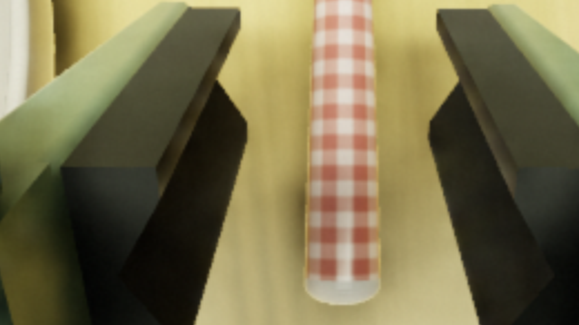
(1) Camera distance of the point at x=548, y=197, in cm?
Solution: 5.3 cm from the camera.
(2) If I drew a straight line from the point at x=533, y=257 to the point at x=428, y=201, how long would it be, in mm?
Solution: Approximately 85 mm.
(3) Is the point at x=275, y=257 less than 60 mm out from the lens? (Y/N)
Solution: N
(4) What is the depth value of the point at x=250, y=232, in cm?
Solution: The camera is 14.8 cm from the point at x=250, y=232.
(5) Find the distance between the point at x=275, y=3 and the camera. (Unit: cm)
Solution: Around 15.1 cm.
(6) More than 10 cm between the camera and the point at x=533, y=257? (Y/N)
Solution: N
